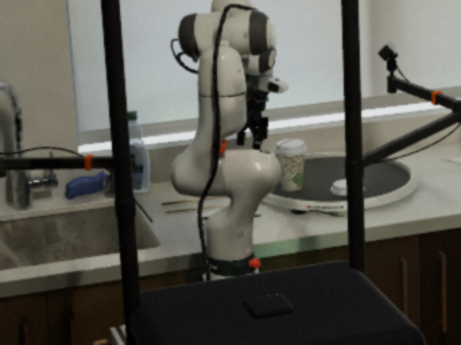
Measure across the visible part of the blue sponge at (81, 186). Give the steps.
Physical size ≈ 11.6 cm
Endpoints: (66, 190), (105, 180)
Size in the image = √((105 − 66)² + (190 − 180)²) = 40 px
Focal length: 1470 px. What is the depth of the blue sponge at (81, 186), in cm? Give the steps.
Depth = focal length × physical size ÷ size in the image = 1470 × 11.6 ÷ 40 = 426.3 cm
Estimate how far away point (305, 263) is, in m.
3.760
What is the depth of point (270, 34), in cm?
341.3
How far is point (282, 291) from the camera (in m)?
3.200
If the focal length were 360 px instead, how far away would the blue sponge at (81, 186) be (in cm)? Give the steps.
Depth = focal length × physical size ÷ size in the image = 360 × 11.6 ÷ 40 = 104.4 cm
